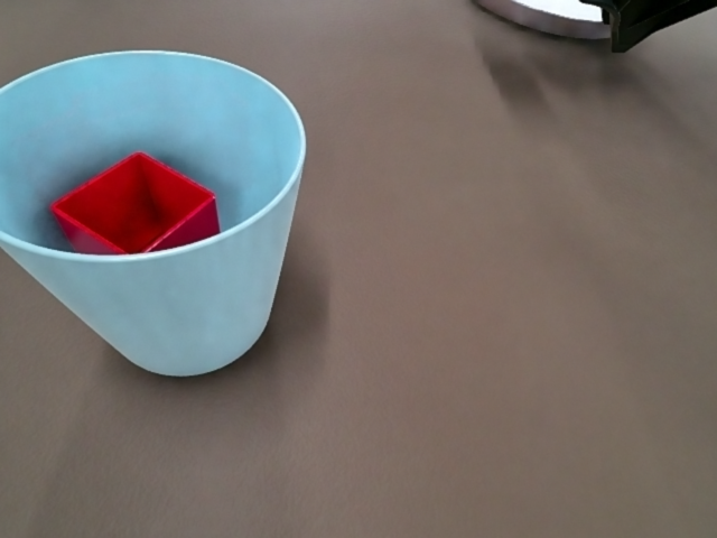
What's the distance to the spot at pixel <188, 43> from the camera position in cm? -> 28.3
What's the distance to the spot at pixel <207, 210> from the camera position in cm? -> 12.6
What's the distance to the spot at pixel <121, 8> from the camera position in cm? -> 29.8
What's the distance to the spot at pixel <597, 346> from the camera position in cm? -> 18.5
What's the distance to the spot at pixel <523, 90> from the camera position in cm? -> 30.6
